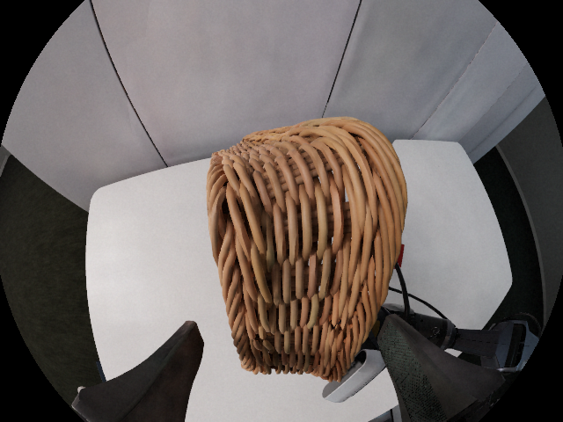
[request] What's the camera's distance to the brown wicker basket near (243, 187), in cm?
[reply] 7.0 centimeters
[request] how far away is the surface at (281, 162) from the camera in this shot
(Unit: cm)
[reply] 7.4 centimeters
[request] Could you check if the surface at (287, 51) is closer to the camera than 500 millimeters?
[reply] Yes
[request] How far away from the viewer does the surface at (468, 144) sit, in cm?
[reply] 73.0 centimeters
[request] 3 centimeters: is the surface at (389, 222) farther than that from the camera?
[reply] Yes
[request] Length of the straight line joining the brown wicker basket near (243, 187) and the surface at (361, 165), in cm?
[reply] 4.2 centimeters
